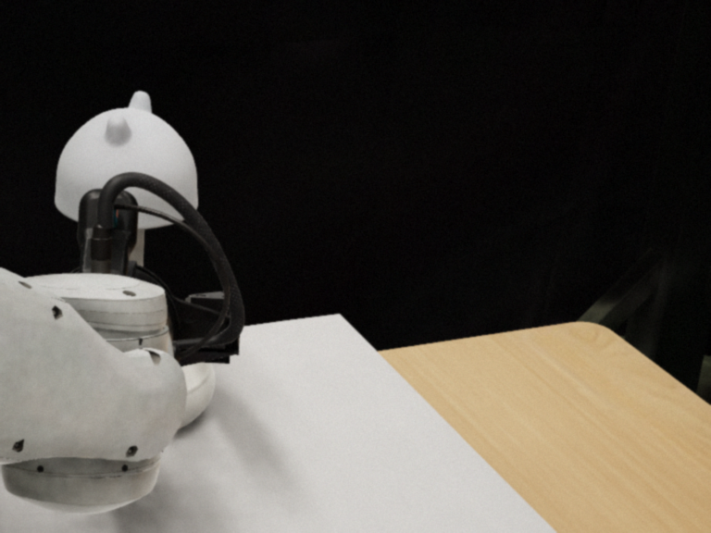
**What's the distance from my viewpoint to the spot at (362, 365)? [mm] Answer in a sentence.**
The scene depth at the spot at (362, 365) is 1087 mm.

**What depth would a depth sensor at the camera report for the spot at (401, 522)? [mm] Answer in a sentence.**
The camera's distance to the spot at (401, 522) comes out to 912 mm.

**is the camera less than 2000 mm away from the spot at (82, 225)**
yes

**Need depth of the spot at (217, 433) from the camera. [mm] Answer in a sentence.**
From the lens, the spot at (217, 433) is about 986 mm away.

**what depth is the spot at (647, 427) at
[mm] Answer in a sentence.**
Measured from the camera, the spot at (647, 427) is 1090 mm away.

